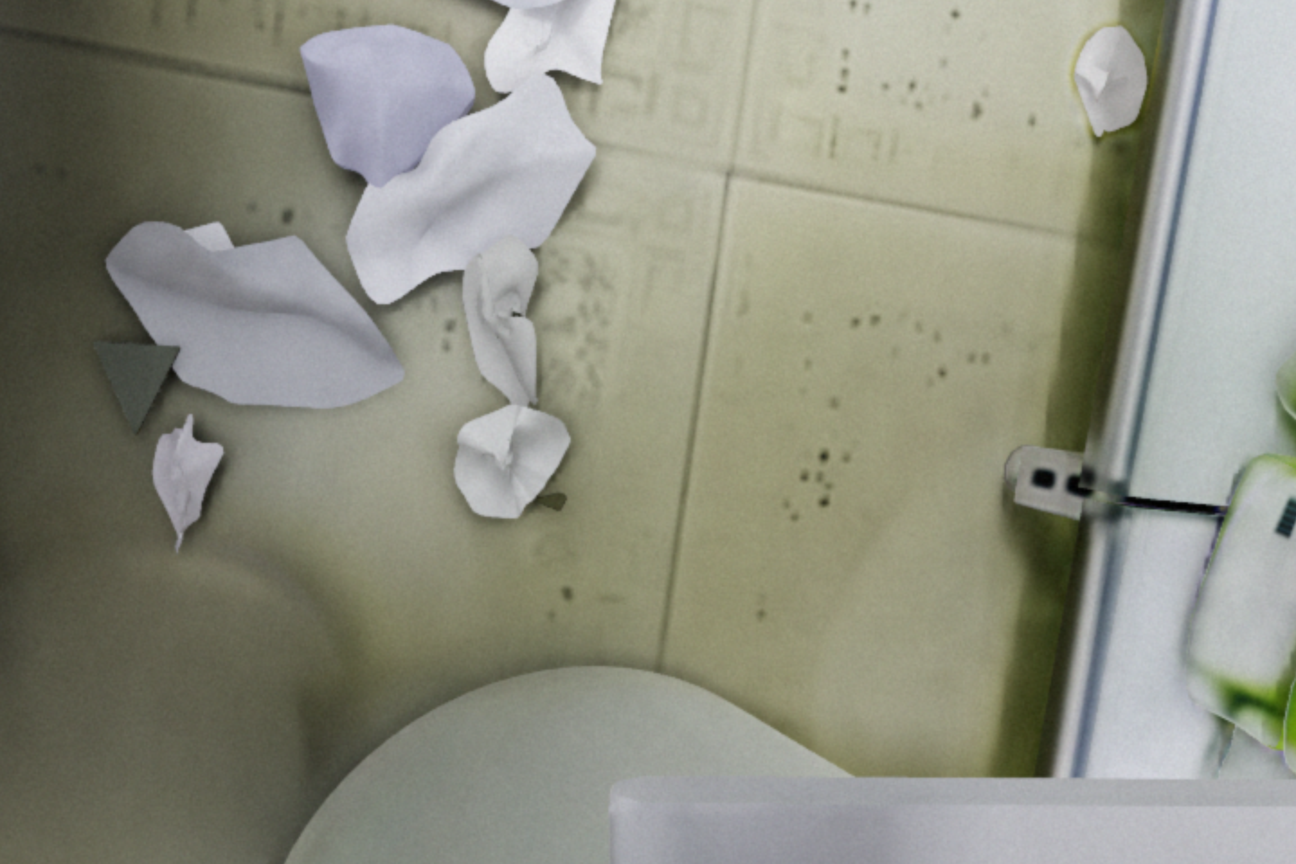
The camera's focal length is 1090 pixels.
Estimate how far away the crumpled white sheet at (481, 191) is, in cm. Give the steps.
True size ≈ 11.5 cm
Endpoints: (354, 265), (583, 133)
Size in the image = √((583 - 354)² + (265 - 133)²) = 264 px
Distance = focal length × true size / size in the image = 1090 × 11.5 / 264 = 47.5 cm
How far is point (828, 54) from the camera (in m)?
0.527
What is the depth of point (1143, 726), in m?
0.473
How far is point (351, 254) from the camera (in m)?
0.474
